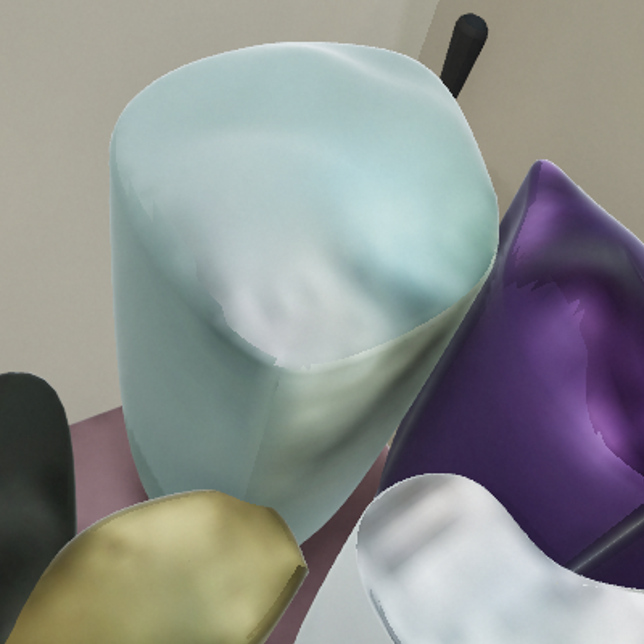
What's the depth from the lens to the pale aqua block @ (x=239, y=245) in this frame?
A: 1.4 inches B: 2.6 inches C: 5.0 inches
C
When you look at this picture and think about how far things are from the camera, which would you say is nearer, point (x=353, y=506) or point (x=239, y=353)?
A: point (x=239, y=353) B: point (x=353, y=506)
A
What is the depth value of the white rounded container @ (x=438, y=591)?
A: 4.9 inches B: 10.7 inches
A
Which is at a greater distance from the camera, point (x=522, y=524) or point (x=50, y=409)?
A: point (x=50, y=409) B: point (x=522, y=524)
A
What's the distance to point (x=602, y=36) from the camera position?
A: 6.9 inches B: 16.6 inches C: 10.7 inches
A
